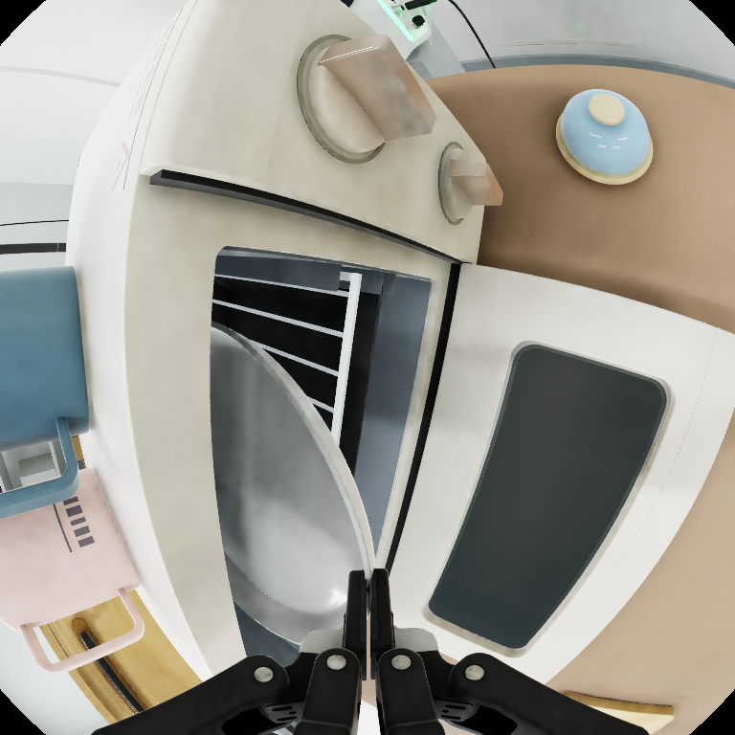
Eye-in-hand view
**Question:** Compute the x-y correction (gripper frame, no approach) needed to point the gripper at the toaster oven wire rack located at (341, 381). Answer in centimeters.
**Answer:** left: 1.1 centimeters, then up: 7.1 centimeters

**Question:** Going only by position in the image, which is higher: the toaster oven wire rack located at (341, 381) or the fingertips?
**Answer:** the toaster oven wire rack located at (341, 381)

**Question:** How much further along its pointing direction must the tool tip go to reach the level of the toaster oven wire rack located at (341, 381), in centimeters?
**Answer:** roughly 3.5 centimeters

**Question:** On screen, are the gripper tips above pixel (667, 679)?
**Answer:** yes

